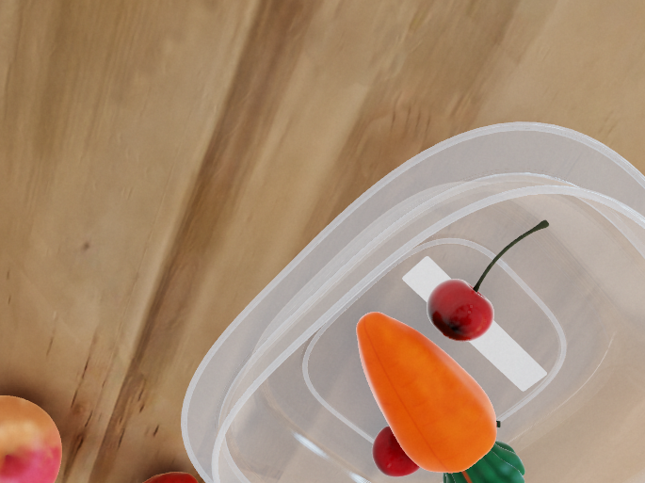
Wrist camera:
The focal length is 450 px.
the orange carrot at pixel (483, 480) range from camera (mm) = 177
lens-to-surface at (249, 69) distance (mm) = 154
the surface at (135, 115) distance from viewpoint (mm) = 154
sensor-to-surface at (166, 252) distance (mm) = 172
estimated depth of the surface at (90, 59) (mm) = 147
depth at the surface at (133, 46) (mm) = 147
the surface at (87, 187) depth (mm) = 160
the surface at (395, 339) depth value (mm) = 165
